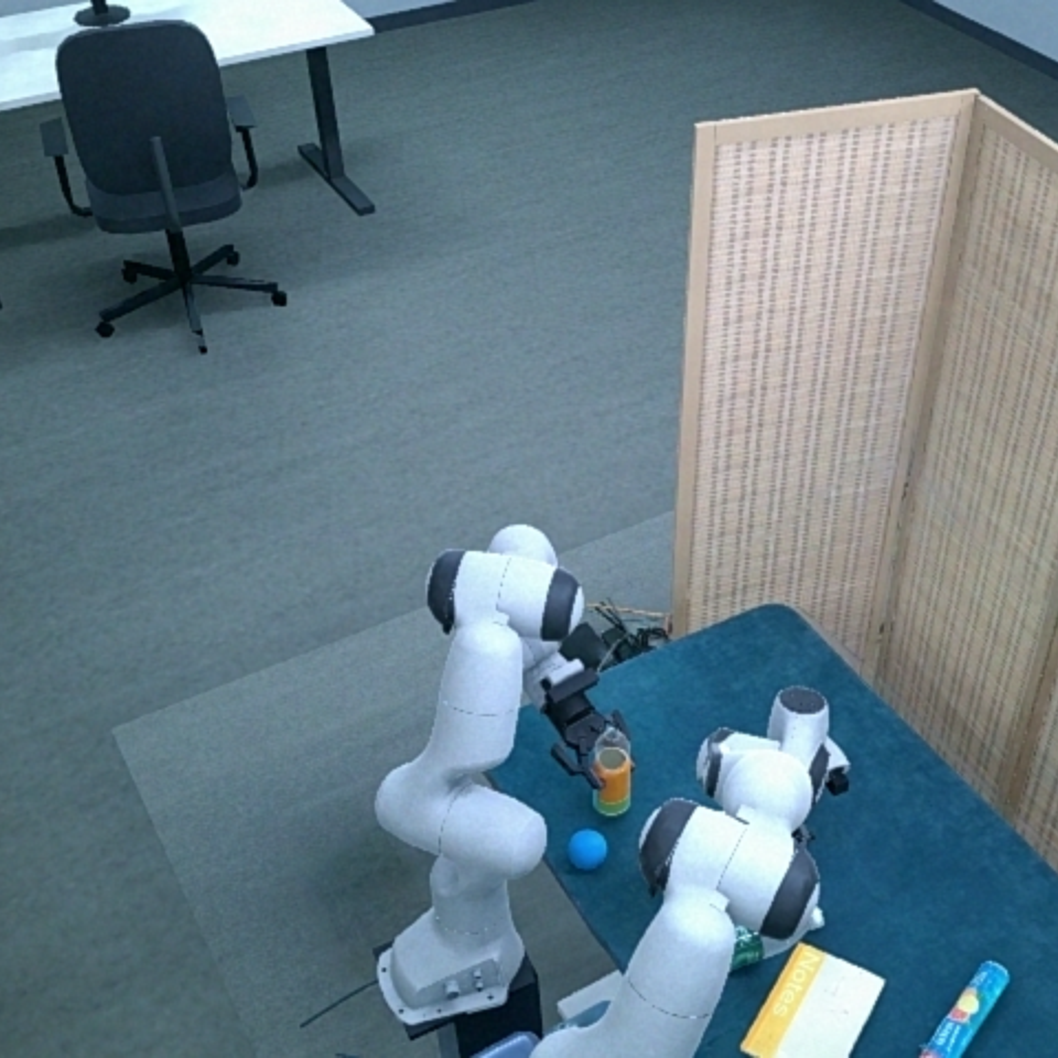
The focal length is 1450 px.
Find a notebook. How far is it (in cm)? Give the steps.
Location: (829, 1001)
Opposite edges: (770, 994), (857, 1037)
Size in the image = √((857 - 770)² + (1037 - 994)²) = 97 px
Real size ≈ 14.5 cm
Depth = focal length × real size / size in the image = 1450 × 14.5 / 97 = 216.8 cm
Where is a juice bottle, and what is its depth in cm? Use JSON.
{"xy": [616, 776], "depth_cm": 238.1}
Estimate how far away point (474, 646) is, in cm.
192.5
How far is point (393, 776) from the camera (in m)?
2.04
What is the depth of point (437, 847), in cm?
201.0
